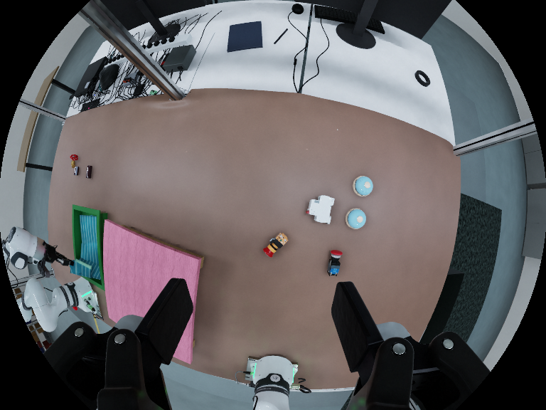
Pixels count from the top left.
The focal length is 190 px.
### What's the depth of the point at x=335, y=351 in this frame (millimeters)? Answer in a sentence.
The point at x=335, y=351 sits 559 mm from the camera.

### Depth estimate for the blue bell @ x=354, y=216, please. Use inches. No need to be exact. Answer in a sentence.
From where the picture was taken, the blue bell @ x=354, y=216 is about 21 in away.

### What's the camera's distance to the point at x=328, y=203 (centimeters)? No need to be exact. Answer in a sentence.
Measured from the camera, the point at x=328, y=203 is 53 cm away.

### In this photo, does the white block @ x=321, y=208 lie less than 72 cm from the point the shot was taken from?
Yes.

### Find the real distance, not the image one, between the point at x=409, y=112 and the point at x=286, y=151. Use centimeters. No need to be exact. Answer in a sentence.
Between the point at x=409, y=112 and the point at x=286, y=151, the distance is 55 cm.

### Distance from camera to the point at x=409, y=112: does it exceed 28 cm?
Yes.

